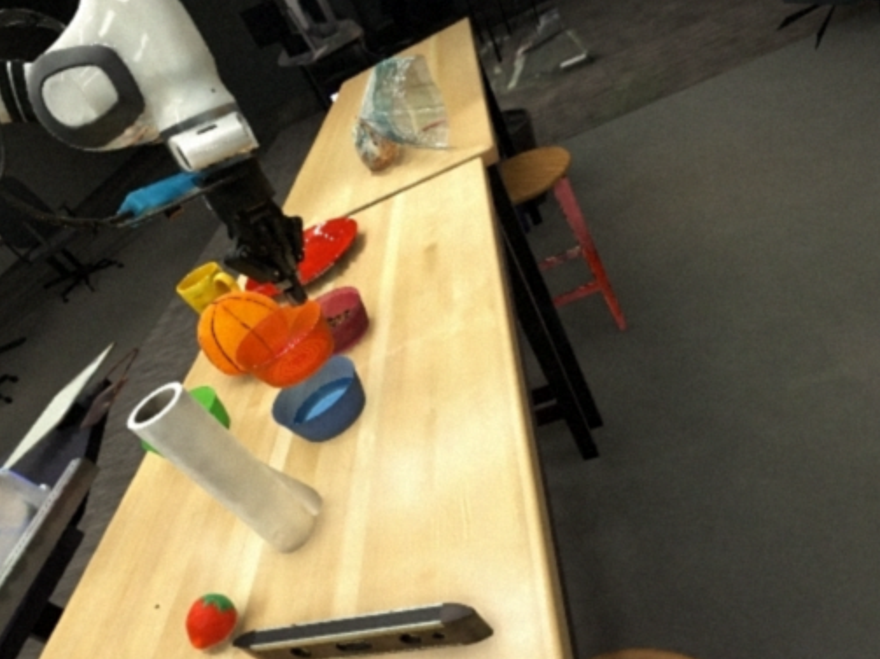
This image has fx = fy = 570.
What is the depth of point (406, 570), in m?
0.51
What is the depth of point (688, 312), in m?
2.01
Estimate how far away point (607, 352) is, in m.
2.03
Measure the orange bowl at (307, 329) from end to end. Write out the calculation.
True span ≈ 10.4 cm
Edge pixels: (257, 377), (321, 313)
Span in the image = √((321 − 257)² + (377 − 313)²) = 91 px
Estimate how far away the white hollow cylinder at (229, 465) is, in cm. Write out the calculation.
True span ≈ 20.9 cm
Edge pixels: (146, 396), (312, 534)
Span in the image = √((312 − 146)² + (534 − 396)²) = 216 px
Distance from the camera = focal length × true span ÷ span in the image = 570 × 20.9 ÷ 216 = 55.2 cm
